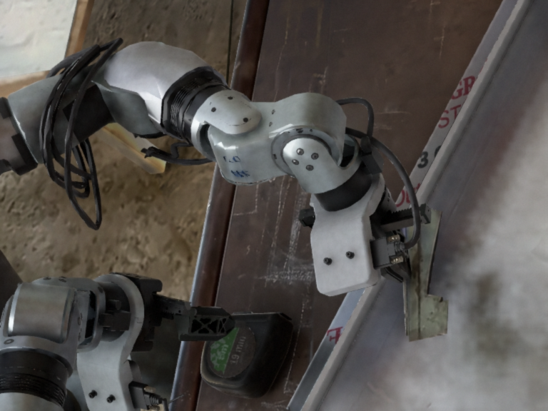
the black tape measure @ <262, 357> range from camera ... 1.40 m
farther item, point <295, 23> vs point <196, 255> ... point <196, 255>
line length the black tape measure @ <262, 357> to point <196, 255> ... 1.15 m
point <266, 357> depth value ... 1.40 m
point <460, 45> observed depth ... 1.47 m
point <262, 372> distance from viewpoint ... 1.40 m
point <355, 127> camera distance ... 1.50 m
